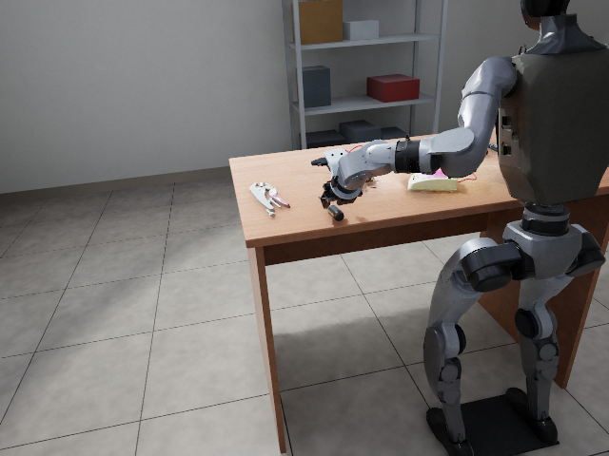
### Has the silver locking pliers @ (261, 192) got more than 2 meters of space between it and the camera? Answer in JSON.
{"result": false}

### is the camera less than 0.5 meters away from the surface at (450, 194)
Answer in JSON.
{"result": false}

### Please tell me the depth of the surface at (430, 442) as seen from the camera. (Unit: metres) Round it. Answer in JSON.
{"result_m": 1.3}

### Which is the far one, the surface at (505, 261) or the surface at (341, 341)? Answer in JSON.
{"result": "surface at (341, 341)"}

